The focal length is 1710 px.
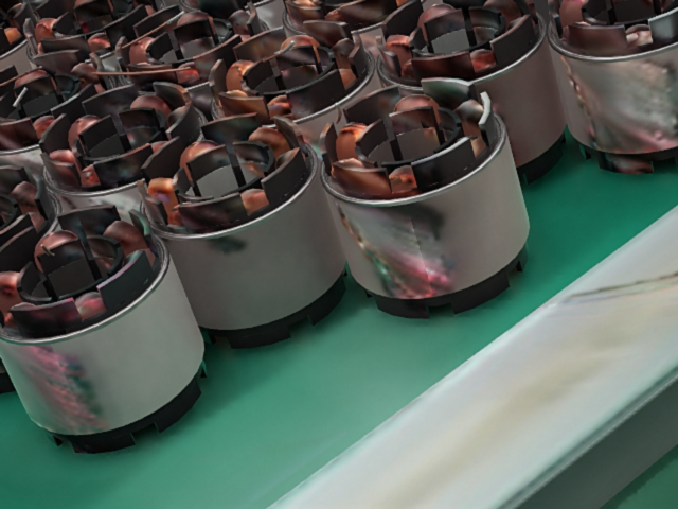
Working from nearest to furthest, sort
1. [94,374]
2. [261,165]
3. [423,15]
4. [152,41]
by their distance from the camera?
[94,374] → [261,165] → [423,15] → [152,41]

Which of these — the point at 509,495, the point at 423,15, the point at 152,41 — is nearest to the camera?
the point at 509,495

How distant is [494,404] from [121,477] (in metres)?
0.085

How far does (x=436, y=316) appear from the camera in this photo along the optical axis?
0.399m

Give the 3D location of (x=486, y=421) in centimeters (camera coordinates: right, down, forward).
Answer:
(3.1, 3.5, 36.0)

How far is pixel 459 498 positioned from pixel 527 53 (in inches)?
5.00

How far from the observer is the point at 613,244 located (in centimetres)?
40.4

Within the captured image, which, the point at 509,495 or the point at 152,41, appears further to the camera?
the point at 152,41

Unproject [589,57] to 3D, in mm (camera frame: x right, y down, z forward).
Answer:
(60, -47, 410)

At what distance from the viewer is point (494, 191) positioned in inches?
15.18

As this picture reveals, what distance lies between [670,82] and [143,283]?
135 millimetres

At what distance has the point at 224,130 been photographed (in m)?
0.421

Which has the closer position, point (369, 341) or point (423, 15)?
point (369, 341)

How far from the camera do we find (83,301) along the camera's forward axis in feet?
1.218

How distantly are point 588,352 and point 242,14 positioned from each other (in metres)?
0.160

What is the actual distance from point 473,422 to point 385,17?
13.9 cm

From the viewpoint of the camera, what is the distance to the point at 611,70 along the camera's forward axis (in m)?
0.408

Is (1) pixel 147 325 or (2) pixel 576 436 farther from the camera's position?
(1) pixel 147 325

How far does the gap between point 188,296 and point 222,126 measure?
45 mm

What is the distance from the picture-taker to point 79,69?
476mm

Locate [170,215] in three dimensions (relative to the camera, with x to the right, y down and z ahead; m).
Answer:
(-0.039, -0.009, 0.394)

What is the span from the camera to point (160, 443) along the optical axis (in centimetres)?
38.7

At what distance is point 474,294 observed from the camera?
395 mm
